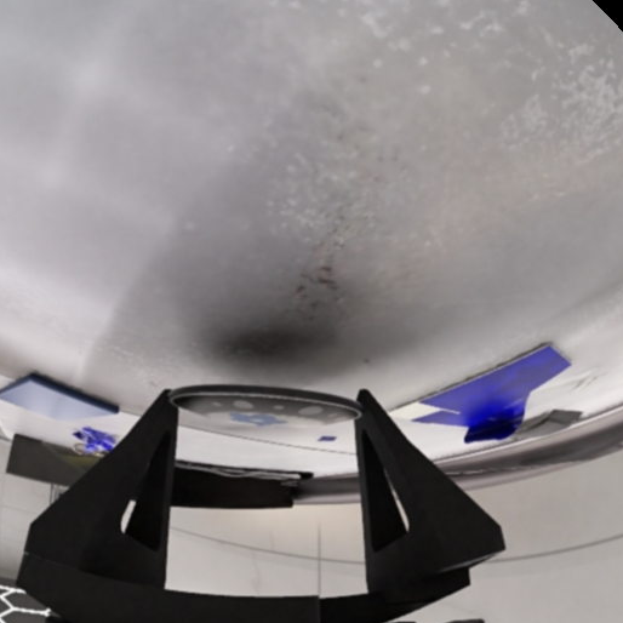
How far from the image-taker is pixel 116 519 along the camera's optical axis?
0.06 metres

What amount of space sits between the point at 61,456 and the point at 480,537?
59.3 cm

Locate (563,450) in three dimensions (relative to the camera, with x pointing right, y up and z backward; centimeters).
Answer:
(37.9, -18.5, -35.2)

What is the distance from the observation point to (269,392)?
0.09 metres

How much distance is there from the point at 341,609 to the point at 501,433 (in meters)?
0.25

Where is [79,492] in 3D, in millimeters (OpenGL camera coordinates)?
(-58, -45, -59)

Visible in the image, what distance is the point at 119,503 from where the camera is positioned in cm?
6.3

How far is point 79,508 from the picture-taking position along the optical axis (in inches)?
2.12

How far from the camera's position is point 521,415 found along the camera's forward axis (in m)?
0.24

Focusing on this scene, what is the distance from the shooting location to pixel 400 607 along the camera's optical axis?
76 millimetres

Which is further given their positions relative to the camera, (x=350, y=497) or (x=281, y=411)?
(x=350, y=497)

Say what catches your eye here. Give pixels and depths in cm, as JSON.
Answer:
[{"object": "blue sheet", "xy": [490, 393], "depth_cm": 18.7}, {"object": "blue rectangular slab", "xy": [41, 399], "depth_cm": 16.0}, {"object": "black strap", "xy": [298, 481], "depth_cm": 54.0}]

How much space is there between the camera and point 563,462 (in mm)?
349

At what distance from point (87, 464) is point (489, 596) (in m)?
0.84

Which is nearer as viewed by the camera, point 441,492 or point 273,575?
point 441,492

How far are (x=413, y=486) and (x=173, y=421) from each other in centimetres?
9.1

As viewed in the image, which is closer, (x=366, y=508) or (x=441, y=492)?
(x=441, y=492)

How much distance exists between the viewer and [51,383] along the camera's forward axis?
14.3 centimetres
